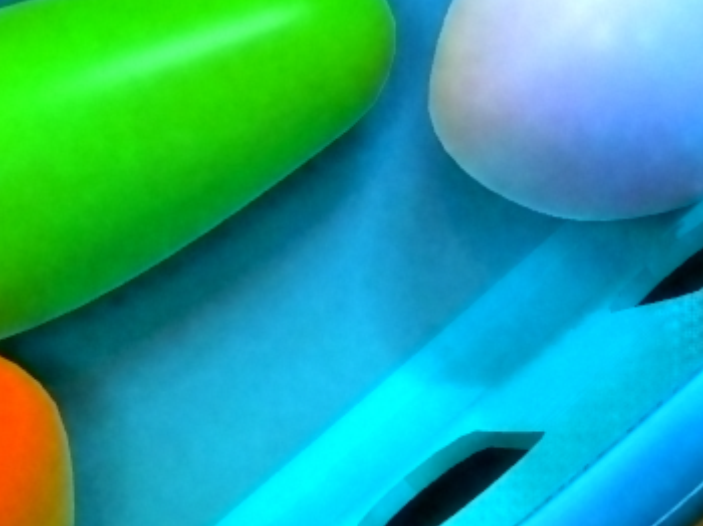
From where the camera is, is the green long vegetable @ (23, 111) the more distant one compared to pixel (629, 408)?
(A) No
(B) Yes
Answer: B
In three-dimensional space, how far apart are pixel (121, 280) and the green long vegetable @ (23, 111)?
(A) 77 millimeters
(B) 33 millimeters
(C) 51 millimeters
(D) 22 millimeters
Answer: D
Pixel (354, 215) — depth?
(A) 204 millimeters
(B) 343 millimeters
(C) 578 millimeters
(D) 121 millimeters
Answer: C
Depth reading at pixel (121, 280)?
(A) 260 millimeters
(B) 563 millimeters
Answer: B
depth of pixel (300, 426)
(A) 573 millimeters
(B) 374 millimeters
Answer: A
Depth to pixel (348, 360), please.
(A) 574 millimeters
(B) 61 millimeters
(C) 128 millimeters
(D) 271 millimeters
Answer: A
